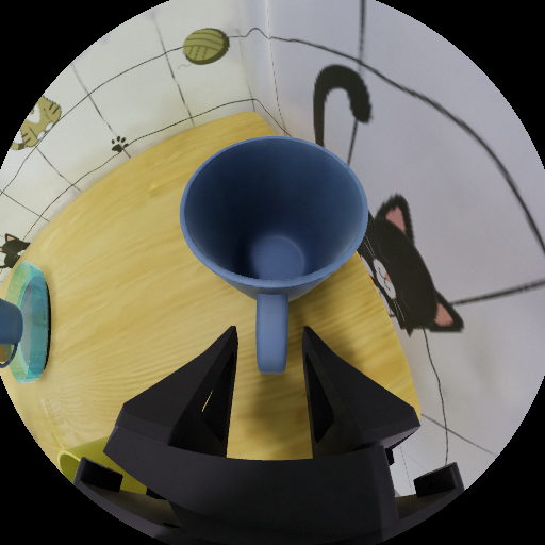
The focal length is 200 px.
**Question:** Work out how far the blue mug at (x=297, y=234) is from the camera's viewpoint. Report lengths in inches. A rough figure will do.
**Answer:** About 7 in from the camera.

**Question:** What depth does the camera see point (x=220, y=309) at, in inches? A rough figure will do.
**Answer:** 7 in or so.

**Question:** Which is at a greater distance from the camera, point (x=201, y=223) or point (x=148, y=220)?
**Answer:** That's point (x=148, y=220).

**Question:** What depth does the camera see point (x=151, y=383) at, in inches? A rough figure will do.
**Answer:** 6 in or so.

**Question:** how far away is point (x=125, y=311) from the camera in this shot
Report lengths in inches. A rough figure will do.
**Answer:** It's roughly 7 in from the lens.

